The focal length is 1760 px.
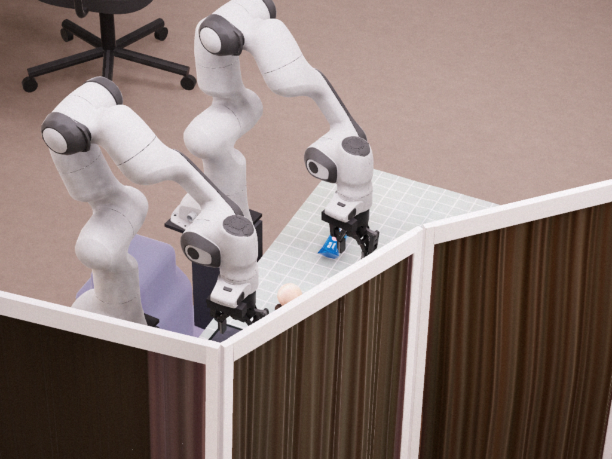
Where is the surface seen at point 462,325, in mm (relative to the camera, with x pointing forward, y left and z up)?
(3303, -295, -180)

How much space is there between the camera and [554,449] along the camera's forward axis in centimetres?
360.8

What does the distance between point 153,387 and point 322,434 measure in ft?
1.297

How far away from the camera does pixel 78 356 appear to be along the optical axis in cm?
300.5

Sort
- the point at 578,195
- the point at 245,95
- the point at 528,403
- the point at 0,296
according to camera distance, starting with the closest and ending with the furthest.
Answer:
1. the point at 0,296
2. the point at 578,195
3. the point at 528,403
4. the point at 245,95

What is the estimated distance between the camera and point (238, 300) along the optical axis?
12.978 feet

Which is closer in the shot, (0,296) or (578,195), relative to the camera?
(0,296)

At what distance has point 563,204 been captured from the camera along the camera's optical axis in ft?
10.572

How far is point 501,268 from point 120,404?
2.478 feet

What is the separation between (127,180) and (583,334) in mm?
2939

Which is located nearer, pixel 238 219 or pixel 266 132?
pixel 238 219

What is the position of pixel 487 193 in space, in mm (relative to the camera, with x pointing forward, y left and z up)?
(6063, -628, 123)

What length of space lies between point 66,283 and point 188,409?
107.88 inches

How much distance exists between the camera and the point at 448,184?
6102mm

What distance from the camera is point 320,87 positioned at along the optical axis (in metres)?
4.271

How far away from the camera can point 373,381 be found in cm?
326.4

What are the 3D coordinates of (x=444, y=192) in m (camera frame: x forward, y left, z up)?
(4.831, -0.382, 0.101)

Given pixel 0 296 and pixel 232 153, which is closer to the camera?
pixel 0 296

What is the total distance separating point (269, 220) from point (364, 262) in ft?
9.498

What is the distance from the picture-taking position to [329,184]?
4.856 m

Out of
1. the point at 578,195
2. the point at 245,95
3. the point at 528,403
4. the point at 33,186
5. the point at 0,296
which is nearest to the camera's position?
the point at 0,296

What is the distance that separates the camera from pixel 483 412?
136.02 inches

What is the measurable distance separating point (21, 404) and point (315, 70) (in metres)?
1.437
